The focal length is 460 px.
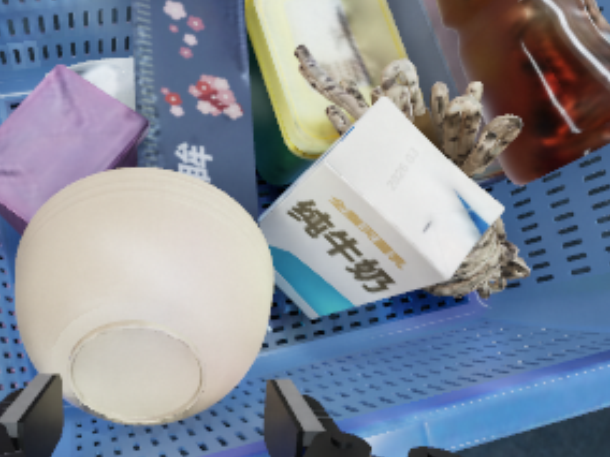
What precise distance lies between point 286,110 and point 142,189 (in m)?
0.10

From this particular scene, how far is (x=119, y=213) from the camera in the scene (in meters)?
0.15

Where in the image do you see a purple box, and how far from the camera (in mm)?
(56, 127), 184 mm

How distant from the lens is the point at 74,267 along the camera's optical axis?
140 mm

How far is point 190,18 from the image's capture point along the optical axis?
0.24 meters

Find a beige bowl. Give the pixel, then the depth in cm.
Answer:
[149, 245], 14.7 cm

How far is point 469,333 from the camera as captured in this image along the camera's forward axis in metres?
0.29

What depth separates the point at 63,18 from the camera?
232 millimetres

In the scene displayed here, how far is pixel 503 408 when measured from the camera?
0.19 metres

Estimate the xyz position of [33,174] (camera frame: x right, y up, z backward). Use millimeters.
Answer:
(-113, 24, -173)

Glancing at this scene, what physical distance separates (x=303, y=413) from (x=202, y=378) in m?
0.05

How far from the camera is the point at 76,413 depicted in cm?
20.1

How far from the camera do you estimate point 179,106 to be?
8.69 inches

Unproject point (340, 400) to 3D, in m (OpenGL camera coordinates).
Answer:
(0.012, -0.073, -0.195)
